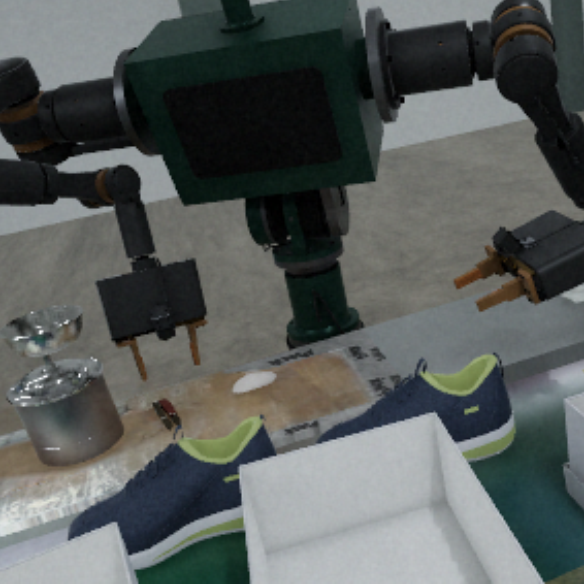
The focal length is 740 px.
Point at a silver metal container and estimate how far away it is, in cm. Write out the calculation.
Location: (60, 419)
Edge pixels: (30, 313), (82, 461)
Span in pixels = √((82 - 30)² + (461 - 313)²) = 157 px
True span ≈ 22.3 cm
Depth = focal length · true span / span in pixels = 740 · 22.3 / 157 = 105.1 cm
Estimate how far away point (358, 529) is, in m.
0.843
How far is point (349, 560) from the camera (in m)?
0.798
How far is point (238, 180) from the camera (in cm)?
115.2
